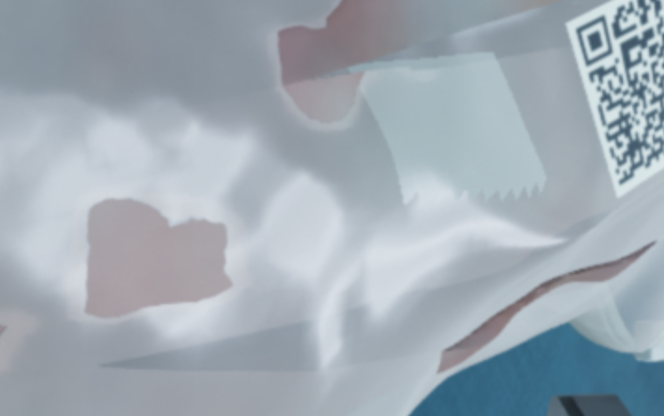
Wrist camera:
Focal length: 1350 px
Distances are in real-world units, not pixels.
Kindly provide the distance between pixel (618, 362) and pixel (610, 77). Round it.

27 centimeters

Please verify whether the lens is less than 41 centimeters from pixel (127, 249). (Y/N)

Y

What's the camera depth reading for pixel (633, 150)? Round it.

28 centimeters

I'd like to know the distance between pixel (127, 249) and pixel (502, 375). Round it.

25 centimeters

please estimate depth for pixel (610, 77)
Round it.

28 centimeters

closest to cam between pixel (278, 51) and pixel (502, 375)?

pixel (278, 51)

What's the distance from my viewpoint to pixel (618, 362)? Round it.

53 centimeters

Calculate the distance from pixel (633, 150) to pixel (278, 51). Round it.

8 centimeters

